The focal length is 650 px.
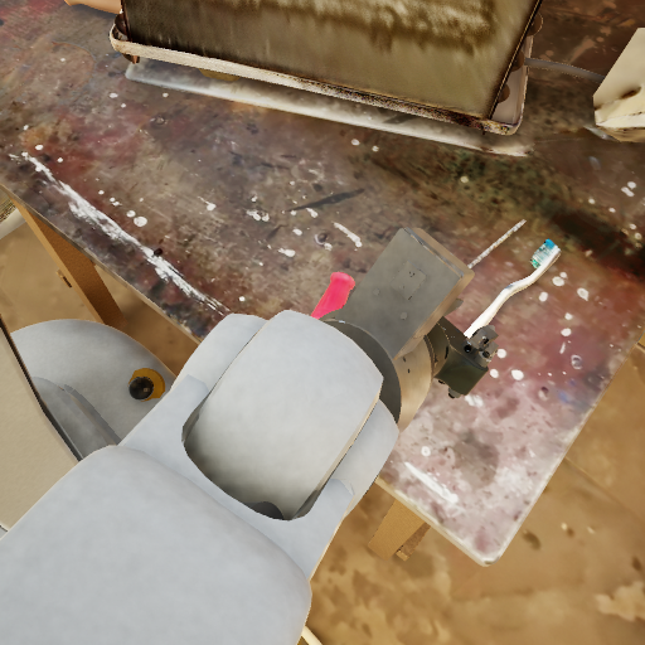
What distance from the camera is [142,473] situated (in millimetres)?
221

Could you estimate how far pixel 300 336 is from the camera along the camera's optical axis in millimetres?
272

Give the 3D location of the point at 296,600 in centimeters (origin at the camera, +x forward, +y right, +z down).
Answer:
(21.6, -0.9, 9.2)

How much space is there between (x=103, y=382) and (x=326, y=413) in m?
0.92

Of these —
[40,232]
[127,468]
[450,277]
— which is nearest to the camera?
[127,468]

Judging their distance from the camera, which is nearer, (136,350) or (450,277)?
(450,277)

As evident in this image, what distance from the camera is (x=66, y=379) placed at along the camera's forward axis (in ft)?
3.60

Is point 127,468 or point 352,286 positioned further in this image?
point 352,286

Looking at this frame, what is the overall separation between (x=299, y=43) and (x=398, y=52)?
0.335 feet

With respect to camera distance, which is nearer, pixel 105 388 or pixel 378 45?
pixel 378 45

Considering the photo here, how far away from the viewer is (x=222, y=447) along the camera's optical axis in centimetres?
25.8

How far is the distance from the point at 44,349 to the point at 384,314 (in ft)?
3.11

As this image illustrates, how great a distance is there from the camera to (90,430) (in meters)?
0.98

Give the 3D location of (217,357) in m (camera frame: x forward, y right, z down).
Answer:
(0.272, -0.044, 0.014)

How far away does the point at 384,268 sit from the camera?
323 mm

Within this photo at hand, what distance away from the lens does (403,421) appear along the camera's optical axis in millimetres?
336

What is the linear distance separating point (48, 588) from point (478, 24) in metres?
0.59

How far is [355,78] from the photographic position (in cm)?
68.7

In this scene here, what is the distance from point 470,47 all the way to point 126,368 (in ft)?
2.50

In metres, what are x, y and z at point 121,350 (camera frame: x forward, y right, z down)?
(1.130, -0.348, 0.049)

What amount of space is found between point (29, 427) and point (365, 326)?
0.53 metres

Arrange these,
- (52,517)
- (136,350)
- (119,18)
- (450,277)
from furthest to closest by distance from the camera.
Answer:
1. (136,350)
2. (119,18)
3. (450,277)
4. (52,517)

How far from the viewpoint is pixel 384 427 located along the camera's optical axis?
0.920 ft
